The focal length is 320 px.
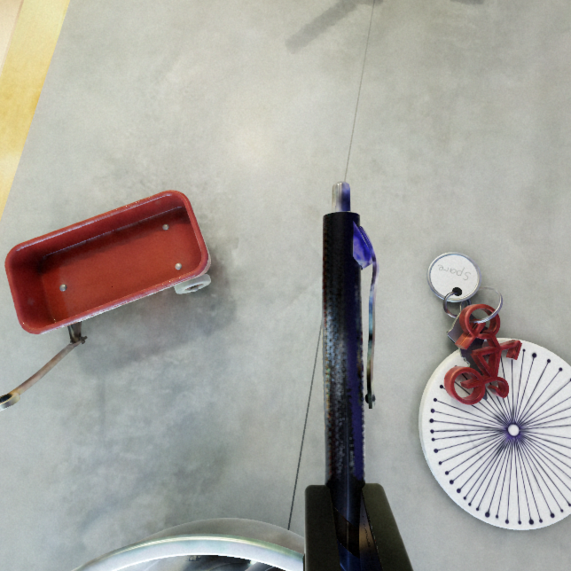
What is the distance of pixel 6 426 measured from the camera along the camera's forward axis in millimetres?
211

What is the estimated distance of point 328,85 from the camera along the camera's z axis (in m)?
0.219

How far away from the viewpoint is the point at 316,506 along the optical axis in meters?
0.082

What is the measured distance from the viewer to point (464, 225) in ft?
0.671

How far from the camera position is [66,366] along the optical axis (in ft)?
0.696

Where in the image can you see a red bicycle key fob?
(468, 333)

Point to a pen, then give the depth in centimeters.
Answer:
(343, 287), 8.8 centimeters

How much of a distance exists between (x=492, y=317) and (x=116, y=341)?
0.739 ft

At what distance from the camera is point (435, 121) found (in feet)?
0.697

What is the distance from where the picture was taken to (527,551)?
0.608ft

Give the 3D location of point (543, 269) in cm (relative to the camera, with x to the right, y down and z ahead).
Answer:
(16.6, -1.1, 19.9)

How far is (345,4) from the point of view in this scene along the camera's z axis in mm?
225

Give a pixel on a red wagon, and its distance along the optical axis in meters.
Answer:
[144,249], 0.190 meters

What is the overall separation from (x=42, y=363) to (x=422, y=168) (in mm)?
275

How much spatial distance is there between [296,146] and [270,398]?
16.5cm

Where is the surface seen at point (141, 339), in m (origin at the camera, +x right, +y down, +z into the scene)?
(-0.089, 0.033, 0.211)

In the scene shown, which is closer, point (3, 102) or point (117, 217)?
point (117, 217)

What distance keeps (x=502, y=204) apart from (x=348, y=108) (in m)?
0.122

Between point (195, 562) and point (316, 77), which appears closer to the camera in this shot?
point (195, 562)

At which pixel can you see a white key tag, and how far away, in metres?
(447,272), 0.198 metres

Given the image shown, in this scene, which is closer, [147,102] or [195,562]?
[195,562]
